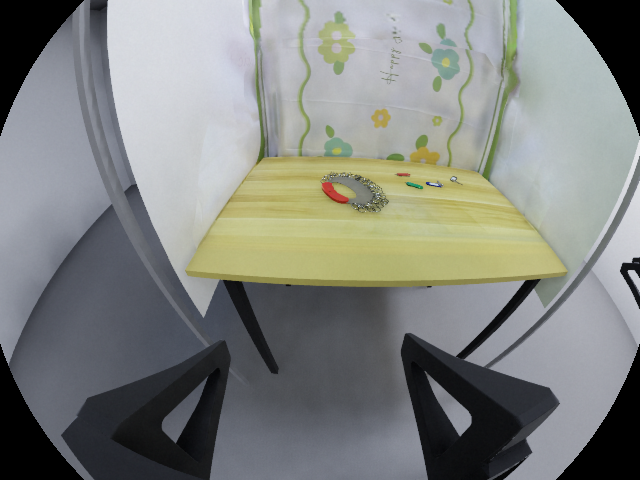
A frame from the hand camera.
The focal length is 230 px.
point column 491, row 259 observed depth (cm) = 44.3
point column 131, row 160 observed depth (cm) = 24.8
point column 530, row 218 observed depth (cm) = 55.7
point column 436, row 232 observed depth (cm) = 51.9
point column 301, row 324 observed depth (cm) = 113.5
